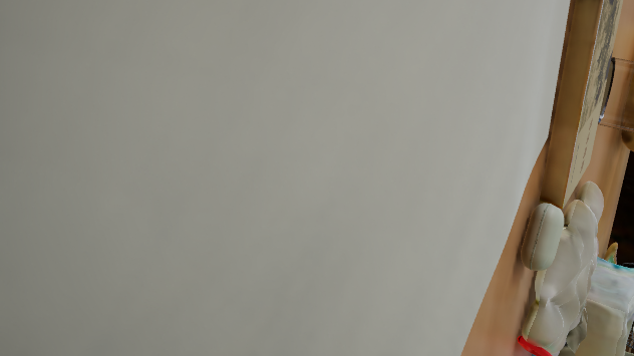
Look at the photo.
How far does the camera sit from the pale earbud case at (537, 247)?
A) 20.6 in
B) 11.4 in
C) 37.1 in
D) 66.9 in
A

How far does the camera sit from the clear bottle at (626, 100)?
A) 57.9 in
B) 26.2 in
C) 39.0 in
B

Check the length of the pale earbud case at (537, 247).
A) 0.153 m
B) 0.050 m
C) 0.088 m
B

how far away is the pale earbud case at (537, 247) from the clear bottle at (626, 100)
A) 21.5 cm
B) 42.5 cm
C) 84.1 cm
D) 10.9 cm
A

